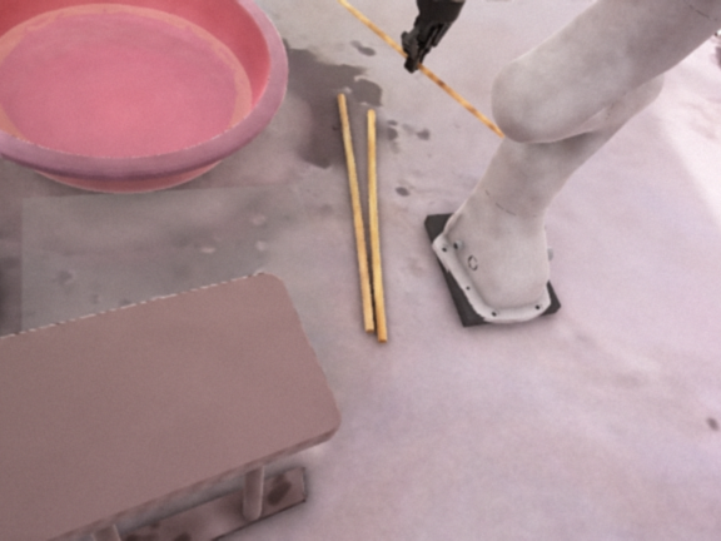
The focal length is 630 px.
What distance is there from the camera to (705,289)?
3.686 ft

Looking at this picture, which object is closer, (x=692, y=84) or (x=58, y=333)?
(x=58, y=333)

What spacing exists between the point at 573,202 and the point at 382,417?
23.49 inches

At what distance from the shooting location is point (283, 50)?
101.3cm

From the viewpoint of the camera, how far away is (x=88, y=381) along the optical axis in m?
0.574

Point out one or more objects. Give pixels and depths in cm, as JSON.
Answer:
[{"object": "long pale stick", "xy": [480, 117], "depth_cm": 108.5}, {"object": "low stool", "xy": [83, 392], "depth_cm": 56.8}]

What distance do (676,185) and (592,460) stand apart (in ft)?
2.231

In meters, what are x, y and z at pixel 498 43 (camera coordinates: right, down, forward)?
(0.316, -0.519, 1.417)

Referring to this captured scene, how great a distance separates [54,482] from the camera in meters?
0.523

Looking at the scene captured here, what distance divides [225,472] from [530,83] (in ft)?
1.675

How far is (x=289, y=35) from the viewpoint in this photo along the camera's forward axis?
4.149ft

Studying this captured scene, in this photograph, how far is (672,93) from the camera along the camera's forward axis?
1.467 m

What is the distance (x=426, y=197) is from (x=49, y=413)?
712 mm

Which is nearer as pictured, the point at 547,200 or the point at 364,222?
the point at 547,200

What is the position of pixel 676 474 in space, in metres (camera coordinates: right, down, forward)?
(0.467, 0.301, 0.900)

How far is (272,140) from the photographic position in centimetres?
109.6

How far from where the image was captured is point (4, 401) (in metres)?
0.551

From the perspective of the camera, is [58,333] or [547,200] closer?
[58,333]
